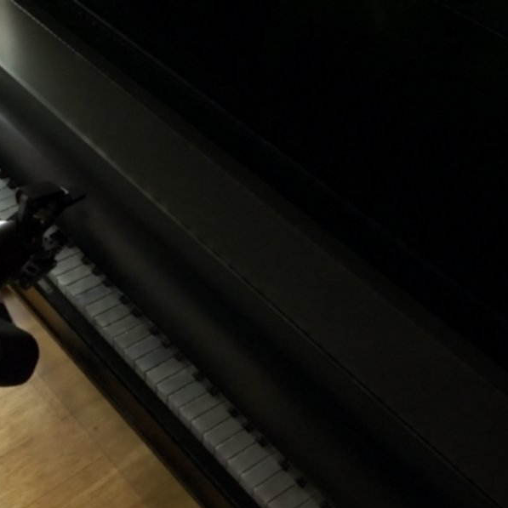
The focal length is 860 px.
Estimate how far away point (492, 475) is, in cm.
95.7
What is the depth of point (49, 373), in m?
2.056
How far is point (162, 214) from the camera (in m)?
1.176
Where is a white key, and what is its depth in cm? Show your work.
Location: (145, 365)
Opposite edges: (137, 373), (166, 348)
Apparent size = √((166 - 137)² + (373 - 348)²) = 38 px
Physical size ≈ 5.1 cm
Depth = focal length × physical size / apparent size = 860 × 5.1 / 38 = 115.4 cm
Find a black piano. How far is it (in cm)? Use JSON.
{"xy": [377, 467], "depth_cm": 83.0}
